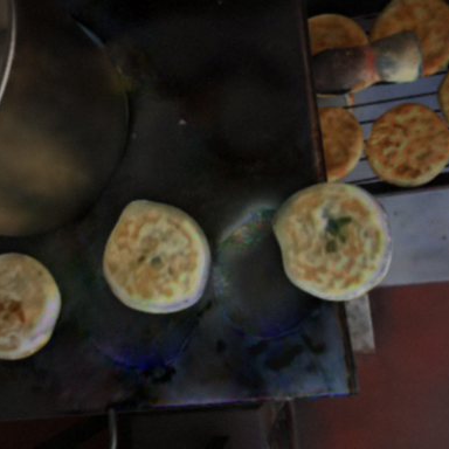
> Estimate the camera's range to the pale pie at (143, 275).
a: 90.2 centimetres b: 207.9 centimetres c: 59.4 centimetres d: 136.9 centimetres
c: 59.4 centimetres
> Teleop here, how wide is the pale pie at (143, 275) so I can set the jaws?
a: 12.0 centimetres b: 20.4 centimetres
a: 12.0 centimetres
